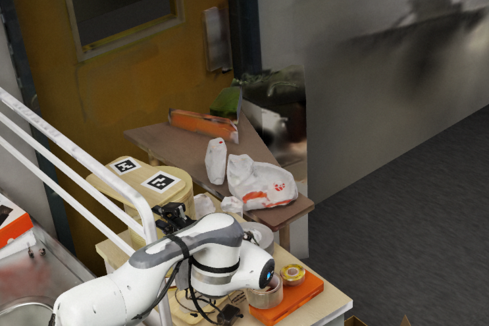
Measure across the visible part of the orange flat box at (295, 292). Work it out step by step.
Actual size ≈ 20.2 cm
Endpoints: (255, 318), (319, 278)
Size in the image = √((319 - 255)² + (318 - 278)²) = 75 px
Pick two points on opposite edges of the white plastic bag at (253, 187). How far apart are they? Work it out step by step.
Actual size ≈ 22.8 cm
Endpoints: (228, 183), (298, 194)
Size in the image = √((298 - 228)² + (194 - 183)²) = 71 px
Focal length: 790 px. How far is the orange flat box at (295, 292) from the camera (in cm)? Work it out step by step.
Distance from the camera = focal length · actual size / size in the image = 790 · 20.2 / 75 = 212.8 cm
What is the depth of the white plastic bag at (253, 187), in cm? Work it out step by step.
Distance from the camera = focal length · actual size / size in the image = 790 · 22.8 / 71 = 253.7 cm
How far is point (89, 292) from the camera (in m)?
1.438
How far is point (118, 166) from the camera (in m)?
2.061
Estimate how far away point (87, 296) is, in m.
1.431
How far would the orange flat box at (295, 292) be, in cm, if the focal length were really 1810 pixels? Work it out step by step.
Distance from the camera = focal length · actual size / size in the image = 1810 · 20.2 / 75 = 487.5 cm
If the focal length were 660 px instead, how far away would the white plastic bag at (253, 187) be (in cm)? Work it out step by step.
Distance from the camera = focal length · actual size / size in the image = 660 · 22.8 / 71 = 211.9 cm
